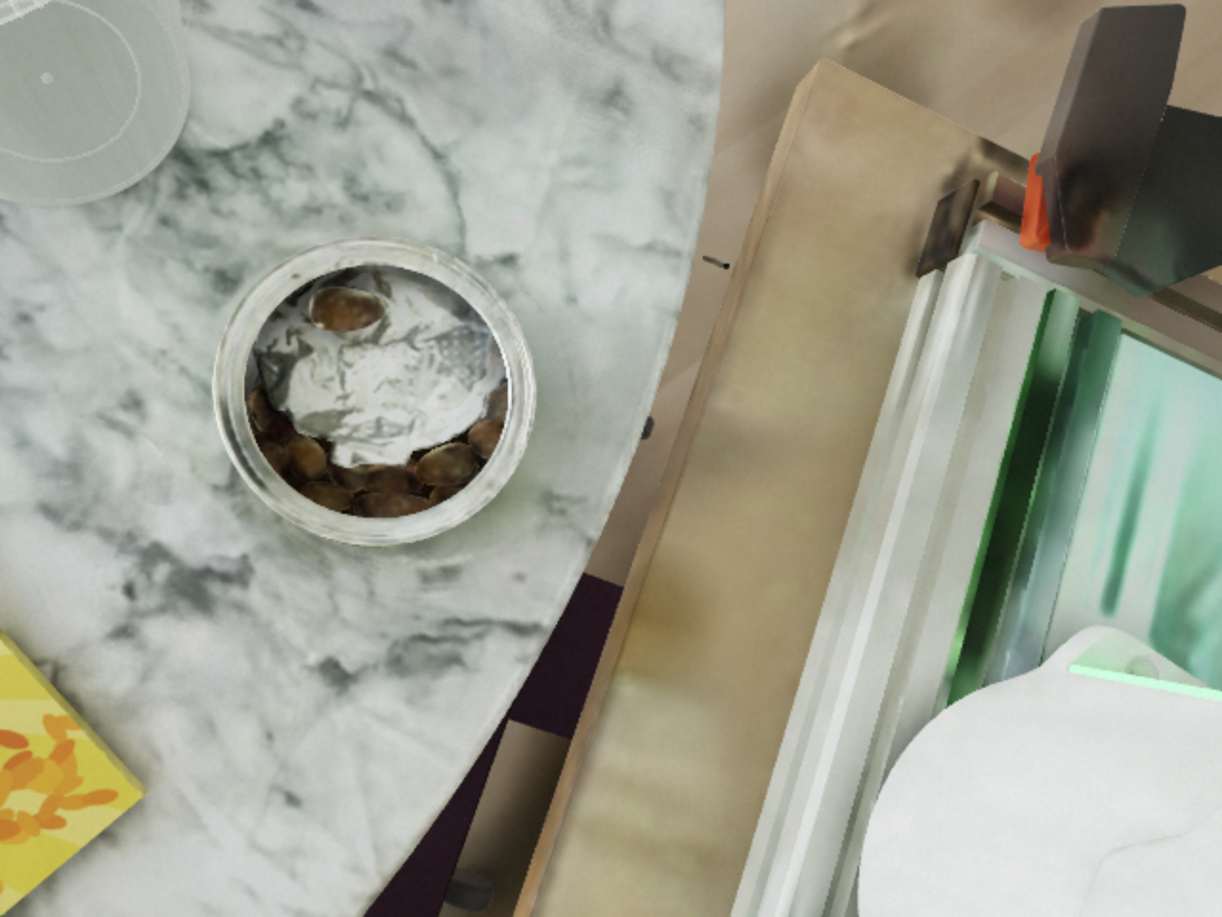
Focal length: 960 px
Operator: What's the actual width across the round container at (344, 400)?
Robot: 3.3 inches
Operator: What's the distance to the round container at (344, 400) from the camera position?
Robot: 10.7 inches
